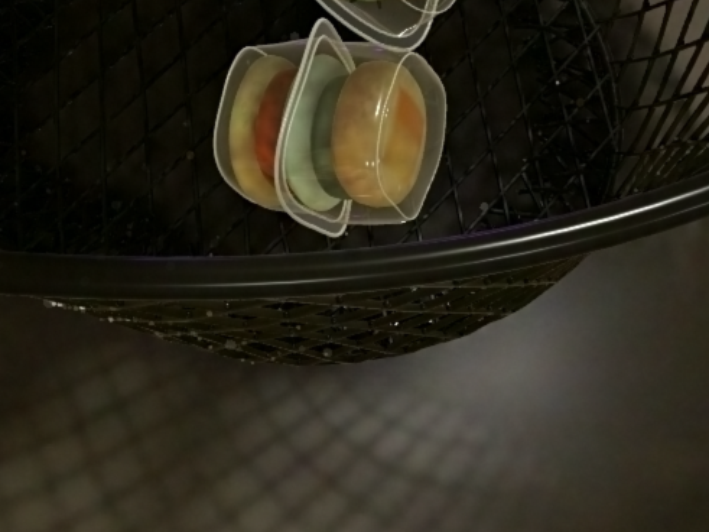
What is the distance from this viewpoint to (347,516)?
16.0 cm

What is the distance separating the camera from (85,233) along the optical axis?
176 millimetres

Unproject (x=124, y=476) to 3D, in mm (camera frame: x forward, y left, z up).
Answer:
(163, 39, -36)

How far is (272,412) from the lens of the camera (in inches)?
6.57

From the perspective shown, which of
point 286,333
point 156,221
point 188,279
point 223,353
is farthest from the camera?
point 156,221

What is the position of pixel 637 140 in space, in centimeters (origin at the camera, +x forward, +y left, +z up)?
(17.4, -5.3, 2.4)

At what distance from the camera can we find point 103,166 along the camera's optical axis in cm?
18.0

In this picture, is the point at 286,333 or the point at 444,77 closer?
the point at 286,333

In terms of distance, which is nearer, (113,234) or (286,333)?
(286,333)

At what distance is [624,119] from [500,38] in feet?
0.104

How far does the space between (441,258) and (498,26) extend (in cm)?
14.4

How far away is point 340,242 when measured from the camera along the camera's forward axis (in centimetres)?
17.4

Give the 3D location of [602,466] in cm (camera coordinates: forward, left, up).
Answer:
(16.3, -4.4, -3.5)

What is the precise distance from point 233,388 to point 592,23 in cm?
10.3

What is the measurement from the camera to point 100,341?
6.76 inches

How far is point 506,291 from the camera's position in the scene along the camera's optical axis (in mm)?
125

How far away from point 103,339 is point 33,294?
112mm

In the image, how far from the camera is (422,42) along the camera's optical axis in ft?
0.619

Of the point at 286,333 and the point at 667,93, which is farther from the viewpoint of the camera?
the point at 667,93

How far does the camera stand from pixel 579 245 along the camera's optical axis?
0.200ft

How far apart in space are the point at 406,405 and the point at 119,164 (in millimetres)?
71

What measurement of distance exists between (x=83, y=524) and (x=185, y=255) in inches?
1.99

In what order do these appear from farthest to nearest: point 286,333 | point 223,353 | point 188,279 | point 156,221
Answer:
1. point 156,221
2. point 223,353
3. point 286,333
4. point 188,279
